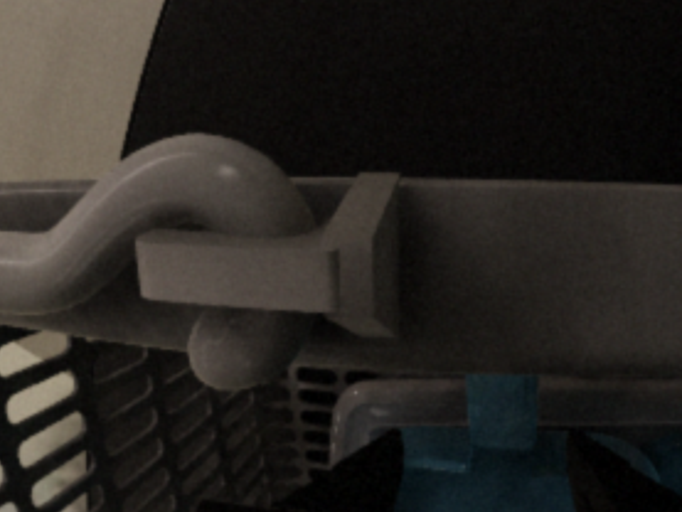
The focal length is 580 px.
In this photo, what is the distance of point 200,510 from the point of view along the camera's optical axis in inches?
4.26

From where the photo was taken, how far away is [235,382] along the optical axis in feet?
0.17

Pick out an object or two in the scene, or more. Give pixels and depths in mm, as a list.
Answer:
- grey basket (552, 267): 50 mm

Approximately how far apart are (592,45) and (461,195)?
0.26m

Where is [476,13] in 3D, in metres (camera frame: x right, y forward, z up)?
(0.065, 0.270, 0.123)

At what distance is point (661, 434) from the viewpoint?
211mm

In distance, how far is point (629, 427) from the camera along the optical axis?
214mm

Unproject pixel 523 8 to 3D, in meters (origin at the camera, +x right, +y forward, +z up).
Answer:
(0.088, 0.264, 0.125)

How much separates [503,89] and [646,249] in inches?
9.81

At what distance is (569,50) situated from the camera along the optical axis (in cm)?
26.2

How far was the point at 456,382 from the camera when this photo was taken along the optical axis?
0.23 metres

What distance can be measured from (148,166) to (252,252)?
0.01 meters

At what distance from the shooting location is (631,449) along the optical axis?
0.653 feet

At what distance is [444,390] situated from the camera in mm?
229

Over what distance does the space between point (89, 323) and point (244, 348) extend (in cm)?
2.6
